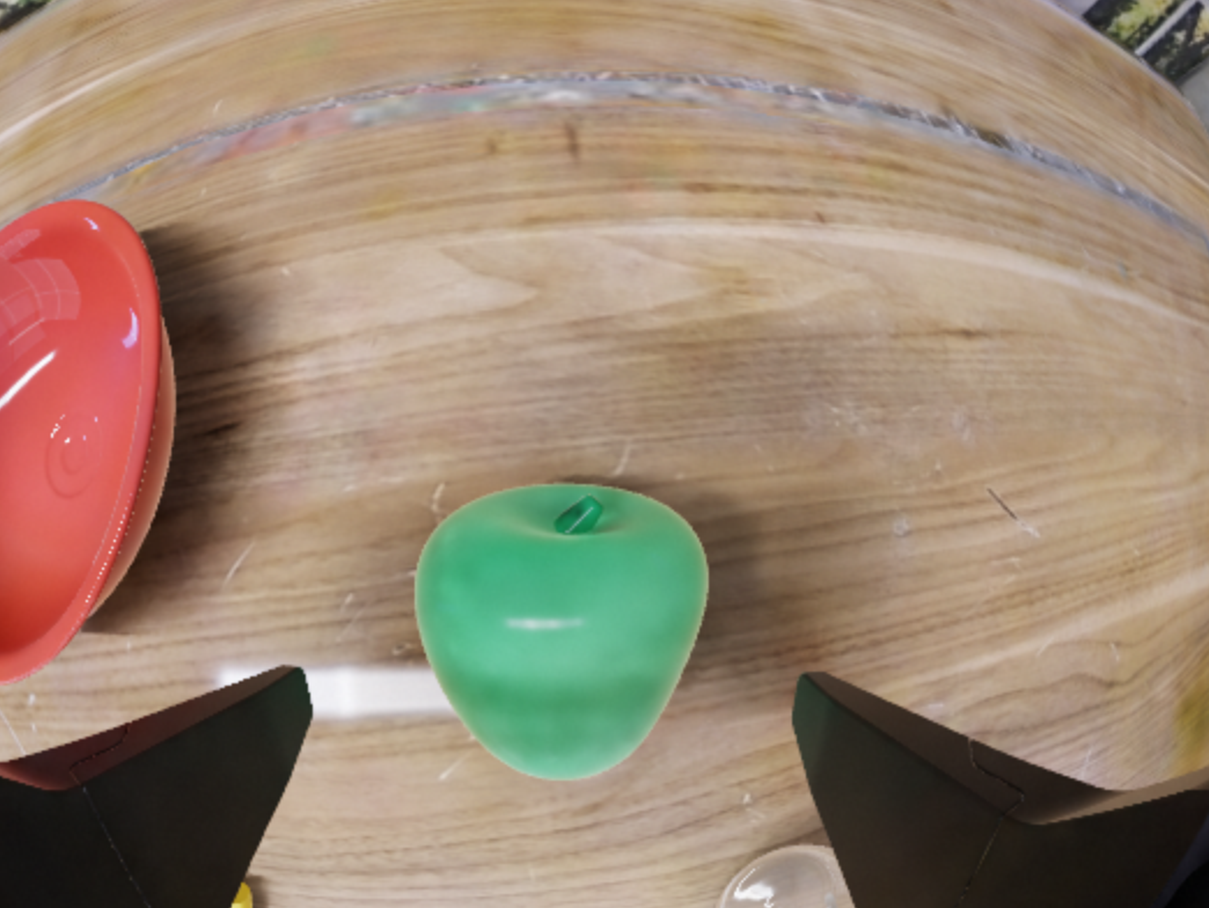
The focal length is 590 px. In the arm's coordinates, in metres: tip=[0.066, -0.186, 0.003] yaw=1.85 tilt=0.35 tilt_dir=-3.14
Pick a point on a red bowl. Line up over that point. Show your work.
Red bowl: at (24, 420)
Going straight down, the gripper lands at: (543, 686)
Error right in the image ≈ -0.215 m
Error up in the image ≈ 0.080 m
Image right, in the arm's axes = (cos(yaw), sin(yaw)) = (cos(1.85), sin(1.85)) = (-0.276, 0.961)
Image up, in the arm's axes = (-sin(yaw), cos(yaw)) = (-0.961, -0.276)
Move = error right * image right + error up * image up = -0.215 * (-0.276, 0.961) + 0.080 * (-0.961, -0.276) = (-0.018, -0.229) m
Goal = tip + move = (0.066, -0.186) + (-0.018, -0.229) = (0.048, -0.415) m
Length of the move = sqrt((-0.018)^2 + (-0.229)^2) = 0.230 m
Already lined up (within 0.02 m)? 0.230 >= 0.02, so no
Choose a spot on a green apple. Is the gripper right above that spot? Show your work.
Green apple: at (570, 573)
Going straight down, the gripper lands at: (543, 686)
Error right in the image ≈ 0.005 m
Error up in the image ≈ 0.022 m
Image right, in the arm's axes = (cos(yaw), sin(yaw)) = (cos(1.85), sin(1.85)) = (-0.276, 0.961)
Image up, in the arm's axes = (-sin(yaw), cos(yaw)) = (-0.961, -0.276)
Move = error right * image right + error up * image up = 0.005 * (-0.276, 0.961) + 0.022 * (-0.961, -0.276) = (-0.023, -0.001) m
Goal = tip + move = (0.066, -0.186) + (-0.023, -0.001) = (0.043, -0.187) m
Length of the move = sqrt((-0.023)^2 + (-0.001)^2) = 0.023 m
Lined up (within 0.02 m)? 0.023 >= 0.02, so no
